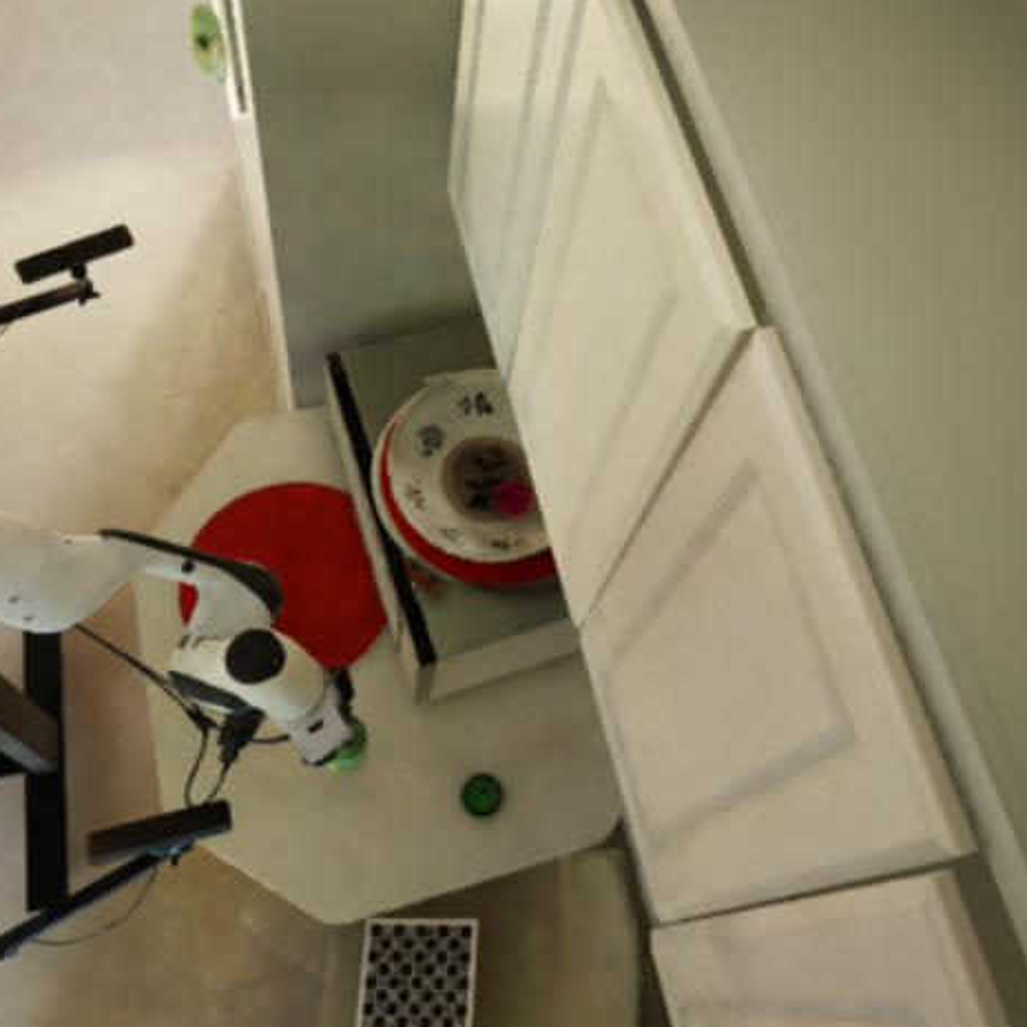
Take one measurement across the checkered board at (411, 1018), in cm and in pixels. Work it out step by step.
Physical size ≈ 19.8 cm
Edges: (356, 1015), (471, 1022)
Size in the image = √((471 − 356)² + (1022 − 1015)²) = 115 px
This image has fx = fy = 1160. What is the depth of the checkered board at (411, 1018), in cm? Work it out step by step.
Distance from the camera = focal length × physical size / size in the image = 1160 × 19.8 / 115 = 199.7 cm
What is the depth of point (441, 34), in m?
1.44
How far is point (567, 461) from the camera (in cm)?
127.6
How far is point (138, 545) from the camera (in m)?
1.38
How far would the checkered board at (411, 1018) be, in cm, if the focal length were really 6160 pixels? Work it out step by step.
Distance from the camera = focal length × physical size / size in the image = 6160 × 19.8 / 115 = 1060.6 cm
